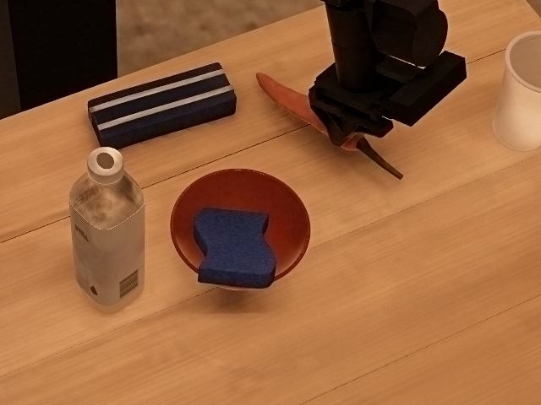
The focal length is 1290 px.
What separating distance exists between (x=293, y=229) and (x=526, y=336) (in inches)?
10.46

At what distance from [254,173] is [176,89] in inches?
6.64

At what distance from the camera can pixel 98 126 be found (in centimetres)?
140.9

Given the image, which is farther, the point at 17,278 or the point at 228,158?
the point at 228,158

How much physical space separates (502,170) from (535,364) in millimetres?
247

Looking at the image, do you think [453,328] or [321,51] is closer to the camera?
[453,328]

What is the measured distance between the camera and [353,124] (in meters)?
1.370

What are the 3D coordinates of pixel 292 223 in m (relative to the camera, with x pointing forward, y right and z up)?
(1.335, 0.023, -0.021)

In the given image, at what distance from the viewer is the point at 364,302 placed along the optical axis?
134.5cm

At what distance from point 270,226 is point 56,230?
226 mm

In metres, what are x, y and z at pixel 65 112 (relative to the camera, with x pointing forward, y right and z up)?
(1.455, -0.231, 0.101)

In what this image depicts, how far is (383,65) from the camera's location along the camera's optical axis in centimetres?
130.1

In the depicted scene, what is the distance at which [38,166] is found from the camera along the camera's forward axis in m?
1.410

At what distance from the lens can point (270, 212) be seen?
1355 mm

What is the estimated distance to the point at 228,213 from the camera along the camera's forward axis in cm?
134.0

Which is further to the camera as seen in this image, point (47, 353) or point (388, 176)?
point (388, 176)

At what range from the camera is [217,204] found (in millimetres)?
1355

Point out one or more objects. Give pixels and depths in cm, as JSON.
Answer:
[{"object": "blue wavy block", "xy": [226, 255], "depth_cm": 126.7}]
